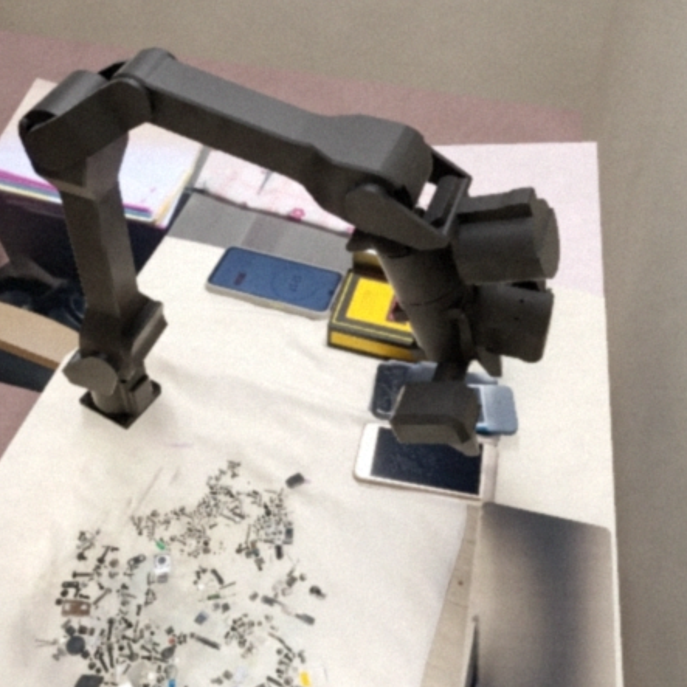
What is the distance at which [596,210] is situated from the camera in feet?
3.885

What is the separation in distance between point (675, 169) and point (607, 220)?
0.537m

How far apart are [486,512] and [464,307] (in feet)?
0.997

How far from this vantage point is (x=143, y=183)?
1183mm

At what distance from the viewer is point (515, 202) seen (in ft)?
1.802

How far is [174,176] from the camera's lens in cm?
119.6

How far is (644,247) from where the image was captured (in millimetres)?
1581

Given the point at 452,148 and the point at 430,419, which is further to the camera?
the point at 452,148

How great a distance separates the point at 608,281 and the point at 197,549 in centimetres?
131.4

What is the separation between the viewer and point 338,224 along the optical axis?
3.757 feet

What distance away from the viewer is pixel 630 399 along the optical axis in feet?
5.011

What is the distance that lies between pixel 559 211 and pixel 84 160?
75.0cm

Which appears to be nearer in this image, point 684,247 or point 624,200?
point 684,247

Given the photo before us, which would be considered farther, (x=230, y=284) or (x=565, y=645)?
(x=230, y=284)

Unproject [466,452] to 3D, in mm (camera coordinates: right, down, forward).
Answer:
(103, 90, 700)

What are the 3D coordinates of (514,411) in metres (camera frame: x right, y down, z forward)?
(0.187, 0.074, 0.912)

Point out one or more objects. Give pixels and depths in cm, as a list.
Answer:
- blue phone (244,276): 104.7 cm
- dark rectangular panel (520,658): 75.5 cm

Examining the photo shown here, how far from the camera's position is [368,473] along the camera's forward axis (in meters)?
0.880
